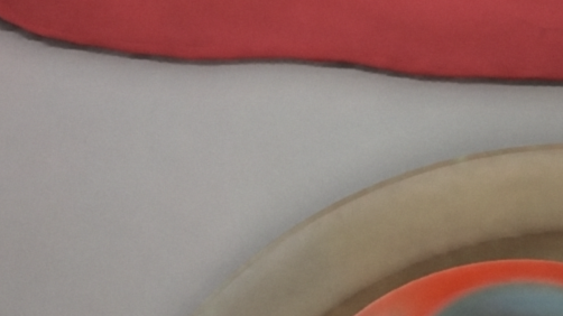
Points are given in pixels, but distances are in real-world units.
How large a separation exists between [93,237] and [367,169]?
0.051m

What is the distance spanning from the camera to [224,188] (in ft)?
0.745

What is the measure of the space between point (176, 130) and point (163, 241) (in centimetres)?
2.0

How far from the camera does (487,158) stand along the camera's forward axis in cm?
18.9

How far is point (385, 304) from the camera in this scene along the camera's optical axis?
0.156 meters

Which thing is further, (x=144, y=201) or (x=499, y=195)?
(x=144, y=201)

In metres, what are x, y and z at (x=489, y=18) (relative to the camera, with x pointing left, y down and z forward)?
(-0.037, -0.025, 0.221)

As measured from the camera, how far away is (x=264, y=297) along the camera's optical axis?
0.188 metres

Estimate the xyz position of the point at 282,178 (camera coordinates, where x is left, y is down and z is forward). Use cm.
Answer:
(0.0, 0.4, 22.7)

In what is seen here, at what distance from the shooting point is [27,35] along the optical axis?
0.746ft

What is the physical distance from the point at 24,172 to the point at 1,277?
0.064ft

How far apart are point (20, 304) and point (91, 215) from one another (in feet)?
0.067

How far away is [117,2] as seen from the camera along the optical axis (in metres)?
0.220

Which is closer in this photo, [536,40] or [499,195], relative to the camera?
[499,195]

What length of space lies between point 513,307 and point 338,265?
43mm

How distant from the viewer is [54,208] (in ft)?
0.745

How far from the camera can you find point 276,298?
188mm

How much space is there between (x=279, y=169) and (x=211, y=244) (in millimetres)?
18

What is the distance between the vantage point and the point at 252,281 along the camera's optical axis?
0.188 meters

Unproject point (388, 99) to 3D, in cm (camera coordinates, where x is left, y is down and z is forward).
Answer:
(-2.0, -1.1, 22.7)
